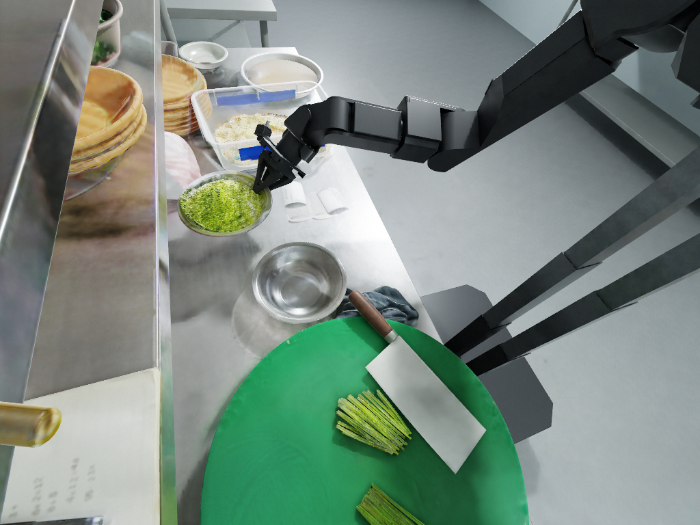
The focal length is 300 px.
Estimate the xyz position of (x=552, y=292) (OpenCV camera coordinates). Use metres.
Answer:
(0.478, 0.070, 0.715)

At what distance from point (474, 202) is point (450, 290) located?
97.5 centimetres

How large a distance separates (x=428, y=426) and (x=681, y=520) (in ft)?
5.227

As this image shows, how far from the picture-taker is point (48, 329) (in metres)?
0.345

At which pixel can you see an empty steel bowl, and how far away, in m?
(283, 294), 0.644 m

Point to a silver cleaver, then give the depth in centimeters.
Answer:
(446, 420), 48.5 centimeters

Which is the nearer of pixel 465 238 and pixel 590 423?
pixel 590 423

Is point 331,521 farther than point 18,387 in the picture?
Yes

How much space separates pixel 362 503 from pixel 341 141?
602 millimetres

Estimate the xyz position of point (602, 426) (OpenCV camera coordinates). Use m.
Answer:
(1.136, 0.739, 1.358)

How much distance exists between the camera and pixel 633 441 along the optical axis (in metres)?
1.342

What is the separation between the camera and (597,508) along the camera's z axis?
1185 millimetres

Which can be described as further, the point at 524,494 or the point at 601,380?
the point at 601,380

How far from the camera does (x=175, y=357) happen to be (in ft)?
1.807

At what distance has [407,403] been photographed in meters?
0.487

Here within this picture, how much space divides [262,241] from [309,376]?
0.348 metres

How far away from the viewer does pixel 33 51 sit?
24.5cm

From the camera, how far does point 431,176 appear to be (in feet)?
7.047

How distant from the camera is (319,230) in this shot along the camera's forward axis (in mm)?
753

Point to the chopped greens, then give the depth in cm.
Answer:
(227, 214), 58.9 cm
